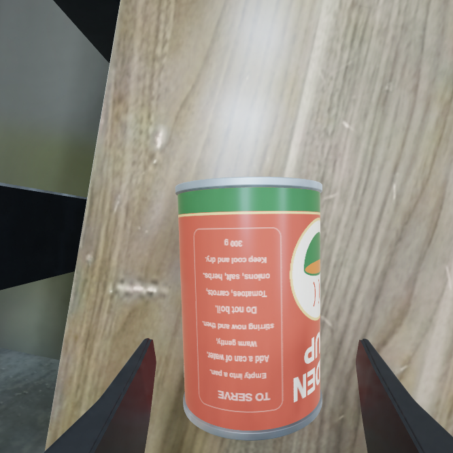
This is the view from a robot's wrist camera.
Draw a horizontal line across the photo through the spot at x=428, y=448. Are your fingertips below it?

No.

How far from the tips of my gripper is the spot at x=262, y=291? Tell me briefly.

Close to 0.02 metres.

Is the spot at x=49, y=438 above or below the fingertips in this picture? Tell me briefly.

In the picture, the spot at x=49, y=438 is below the fingertips.

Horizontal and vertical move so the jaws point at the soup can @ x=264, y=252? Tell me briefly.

0.00 metres right and 0.03 metres up, roughly.

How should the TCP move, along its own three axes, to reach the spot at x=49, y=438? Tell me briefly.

Head 0.13 metres left, 0.10 metres down and 0.04 metres forward.

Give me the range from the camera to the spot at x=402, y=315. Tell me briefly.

The spot at x=402, y=315 sits about 0.19 metres away.

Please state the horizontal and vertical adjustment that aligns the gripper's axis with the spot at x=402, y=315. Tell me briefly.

Move the gripper 0.09 metres right and 0.03 metres down.

